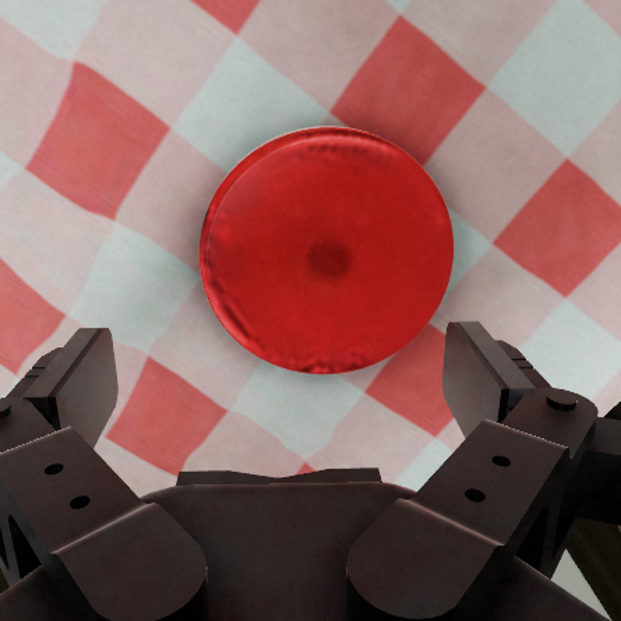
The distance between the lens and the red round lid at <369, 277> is 8.6 in.
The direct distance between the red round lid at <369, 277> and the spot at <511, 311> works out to 2.6 in.
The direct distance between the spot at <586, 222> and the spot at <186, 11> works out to 6.7 in.
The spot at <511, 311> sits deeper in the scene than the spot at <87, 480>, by 6.5 in.
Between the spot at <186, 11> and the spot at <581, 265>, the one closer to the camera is the spot at <186, 11>.
